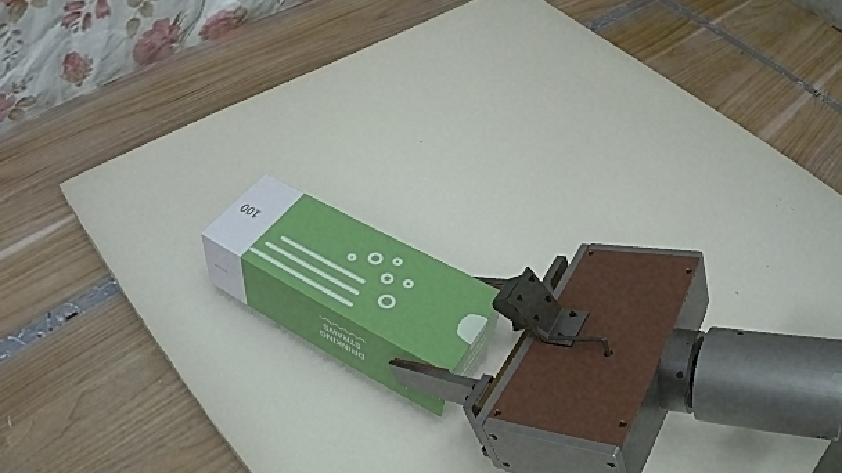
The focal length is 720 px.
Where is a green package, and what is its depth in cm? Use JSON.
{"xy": [292, 239], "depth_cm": 49.7}
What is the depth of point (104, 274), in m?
0.57
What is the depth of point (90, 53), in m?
0.71
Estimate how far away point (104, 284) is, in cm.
56.3
